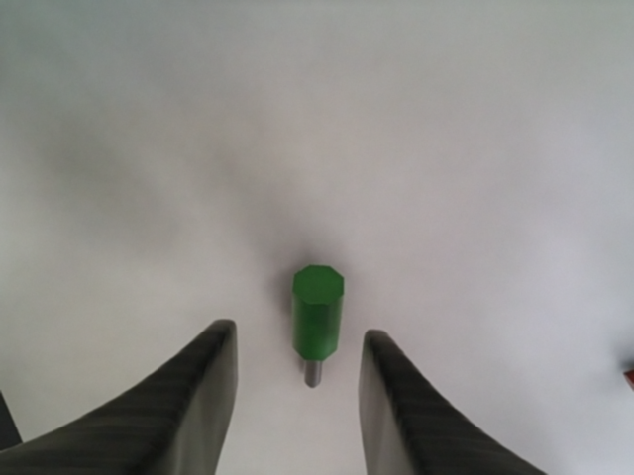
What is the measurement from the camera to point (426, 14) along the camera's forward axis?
0.09 meters

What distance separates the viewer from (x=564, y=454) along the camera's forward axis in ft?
0.58

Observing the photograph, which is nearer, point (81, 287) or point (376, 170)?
point (376, 170)

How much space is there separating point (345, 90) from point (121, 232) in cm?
7.5

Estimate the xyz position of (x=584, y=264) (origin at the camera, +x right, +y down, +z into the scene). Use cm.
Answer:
(7.8, 0.8, 12.3)

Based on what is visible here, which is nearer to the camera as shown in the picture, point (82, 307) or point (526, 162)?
point (526, 162)

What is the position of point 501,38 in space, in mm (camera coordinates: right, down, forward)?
(40, -43, 91)

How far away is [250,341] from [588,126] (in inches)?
4.60

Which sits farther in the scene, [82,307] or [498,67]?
[82,307]

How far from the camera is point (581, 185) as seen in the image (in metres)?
0.11

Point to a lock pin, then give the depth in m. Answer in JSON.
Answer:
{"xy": [321, 281], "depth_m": 0.116}

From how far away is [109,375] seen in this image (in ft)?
0.53

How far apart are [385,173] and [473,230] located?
0.03 m

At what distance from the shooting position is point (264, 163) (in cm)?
11.0

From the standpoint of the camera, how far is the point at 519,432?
6.70 inches

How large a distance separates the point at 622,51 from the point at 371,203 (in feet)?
0.21

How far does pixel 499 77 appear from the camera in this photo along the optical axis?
0.10 meters

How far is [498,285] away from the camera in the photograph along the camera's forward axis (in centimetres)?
12.9
